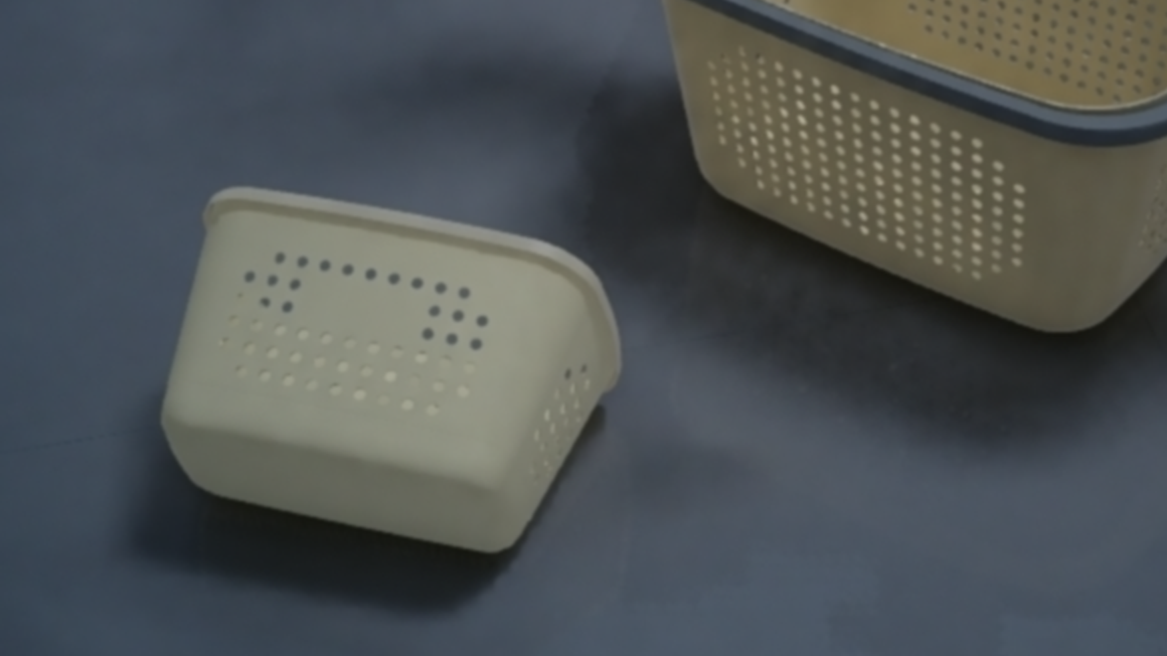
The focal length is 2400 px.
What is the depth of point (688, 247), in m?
1.383
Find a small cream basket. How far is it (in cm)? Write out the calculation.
Position in the image: (233, 438)
Opposite edges: (183, 326), (590, 413)
Size in pixels = √((590 − 183)² + (413 − 326)²) = 416 px
True size ≈ 20.6 cm
Depth = focal length × true size ÷ size in pixels = 2400 × 20.6 ÷ 416 = 118.8 cm
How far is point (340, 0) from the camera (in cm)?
158.3
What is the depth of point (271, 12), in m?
1.574
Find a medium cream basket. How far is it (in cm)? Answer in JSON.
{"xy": [901, 122], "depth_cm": 125.7}
